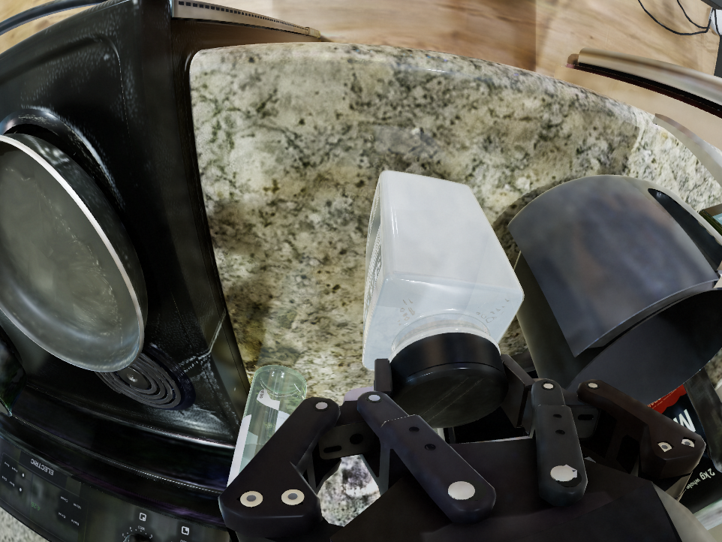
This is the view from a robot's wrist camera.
In this image, the depth of the frying pan at [64, 274] is roughly 0.260 m.
Of the spot at pixel [511, 155] and the sea salt jar at [434, 267], the one sitting further away is the spot at pixel [511, 155].
Measured from the camera, the oven door at [247, 18] is 0.316 m away.
